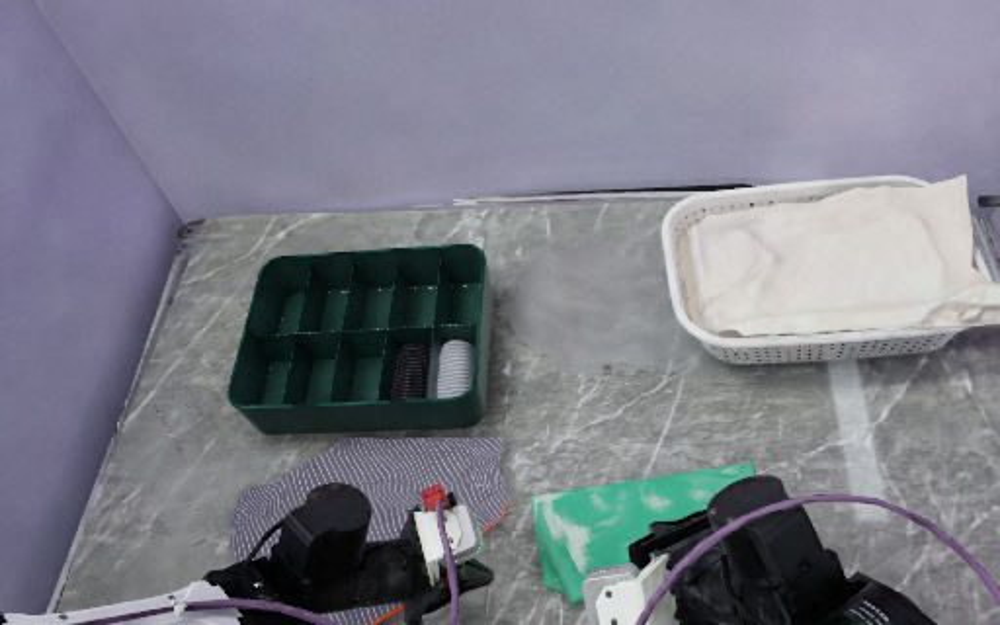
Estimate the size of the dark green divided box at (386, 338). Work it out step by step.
Actual size ≈ 32.1 cm
Endpoints: (240, 344), (489, 335)
Apparent size = √((489 − 240)² + (344 − 335)²) = 249 px
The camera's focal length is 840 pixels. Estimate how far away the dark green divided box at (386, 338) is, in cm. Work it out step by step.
Distance from the camera = focal length × actual size ÷ apparent size = 840 × 32.1 ÷ 249 = 108.3 cm
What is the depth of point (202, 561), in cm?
98.0
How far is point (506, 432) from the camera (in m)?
1.025
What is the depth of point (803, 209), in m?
1.068
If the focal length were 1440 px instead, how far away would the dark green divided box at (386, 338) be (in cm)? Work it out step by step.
Distance from the camera = focal length × actual size ÷ apparent size = 1440 × 32.1 ÷ 249 = 185.6 cm
